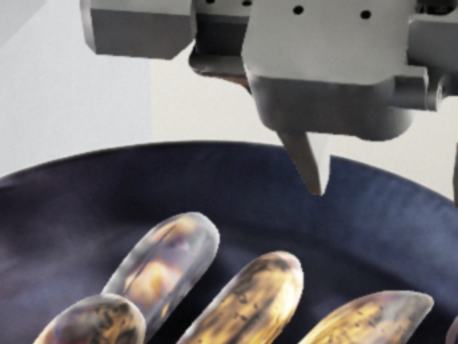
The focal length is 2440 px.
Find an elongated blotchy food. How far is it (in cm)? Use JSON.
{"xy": [191, 234], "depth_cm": 94.6}
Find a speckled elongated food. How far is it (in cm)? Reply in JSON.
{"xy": [378, 322], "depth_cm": 89.4}
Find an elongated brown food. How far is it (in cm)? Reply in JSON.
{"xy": [264, 312], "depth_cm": 90.9}
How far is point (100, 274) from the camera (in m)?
0.969
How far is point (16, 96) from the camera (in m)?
1.102
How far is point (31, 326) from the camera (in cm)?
95.1
